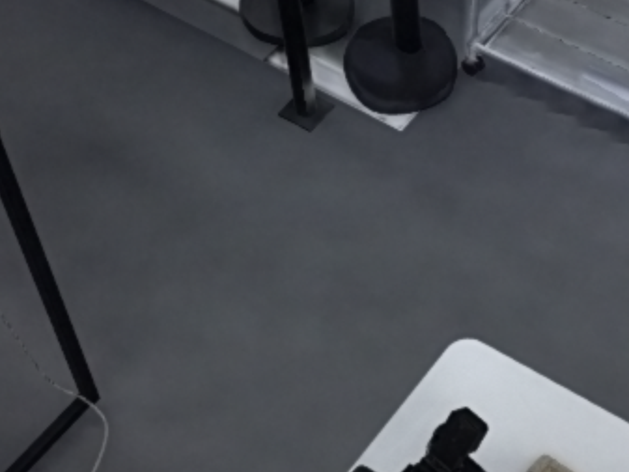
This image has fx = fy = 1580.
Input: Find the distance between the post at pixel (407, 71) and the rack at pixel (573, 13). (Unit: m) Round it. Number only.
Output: 0.4
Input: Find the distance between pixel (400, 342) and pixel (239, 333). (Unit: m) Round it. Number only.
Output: 0.4
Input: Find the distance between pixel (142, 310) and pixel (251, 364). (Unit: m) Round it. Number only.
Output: 0.3
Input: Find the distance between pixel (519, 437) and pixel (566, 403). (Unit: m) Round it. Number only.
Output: 0.1
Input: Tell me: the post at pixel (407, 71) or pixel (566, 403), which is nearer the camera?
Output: pixel (566, 403)
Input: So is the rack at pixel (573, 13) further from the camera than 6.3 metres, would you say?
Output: no
